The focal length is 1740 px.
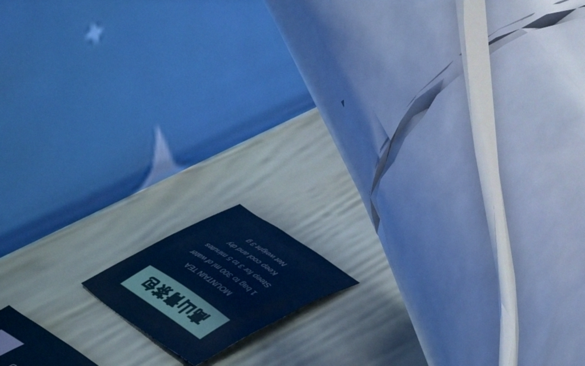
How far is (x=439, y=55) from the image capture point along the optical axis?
0.304 m

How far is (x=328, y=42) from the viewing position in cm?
32.8

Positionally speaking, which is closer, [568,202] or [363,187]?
[568,202]

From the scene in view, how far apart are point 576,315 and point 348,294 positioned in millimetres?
486

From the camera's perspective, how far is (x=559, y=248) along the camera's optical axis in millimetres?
266

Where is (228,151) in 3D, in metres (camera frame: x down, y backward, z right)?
(-0.015, -0.830, -0.031)

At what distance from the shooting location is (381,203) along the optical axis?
1.036 feet

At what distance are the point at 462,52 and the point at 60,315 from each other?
0.481m

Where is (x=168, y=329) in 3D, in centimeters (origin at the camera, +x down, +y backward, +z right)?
(6.0, -71.2, -5.1)

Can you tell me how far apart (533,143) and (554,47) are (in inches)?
0.76

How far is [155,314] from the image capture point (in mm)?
720

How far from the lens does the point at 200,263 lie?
0.743 meters

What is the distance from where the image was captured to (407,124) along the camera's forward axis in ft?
1.012

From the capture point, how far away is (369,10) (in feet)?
1.046

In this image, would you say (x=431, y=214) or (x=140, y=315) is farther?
(x=140, y=315)

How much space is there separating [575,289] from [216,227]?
20.49 inches

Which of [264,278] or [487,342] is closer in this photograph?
[487,342]
